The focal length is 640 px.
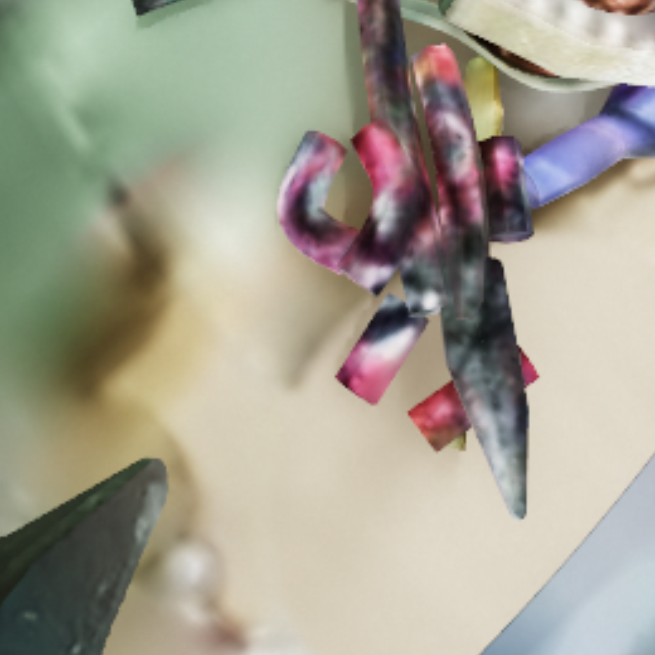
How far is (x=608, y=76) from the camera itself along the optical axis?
155 mm

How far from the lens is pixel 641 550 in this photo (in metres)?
0.189

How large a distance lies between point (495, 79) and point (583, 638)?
0.609 feet

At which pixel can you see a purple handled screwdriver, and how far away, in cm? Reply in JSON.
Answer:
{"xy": [618, 122], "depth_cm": 17.4}

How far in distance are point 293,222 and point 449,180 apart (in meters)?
0.044

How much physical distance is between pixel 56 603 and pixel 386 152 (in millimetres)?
131

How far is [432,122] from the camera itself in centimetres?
16.7

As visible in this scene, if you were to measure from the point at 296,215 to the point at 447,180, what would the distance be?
0.042 meters

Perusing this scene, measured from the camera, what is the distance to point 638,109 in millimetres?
171

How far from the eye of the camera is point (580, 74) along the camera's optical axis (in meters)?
0.154

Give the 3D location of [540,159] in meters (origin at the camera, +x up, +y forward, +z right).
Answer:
(0.048, 0.173, 0.060)

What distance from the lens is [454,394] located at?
0.555 feet

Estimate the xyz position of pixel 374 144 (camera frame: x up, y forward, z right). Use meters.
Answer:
(0.047, 0.161, 0.011)

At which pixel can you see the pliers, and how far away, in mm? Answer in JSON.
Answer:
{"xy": [469, 308], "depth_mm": 158}

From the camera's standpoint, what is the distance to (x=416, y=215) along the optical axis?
0.161 m

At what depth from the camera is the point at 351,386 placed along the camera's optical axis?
173 millimetres
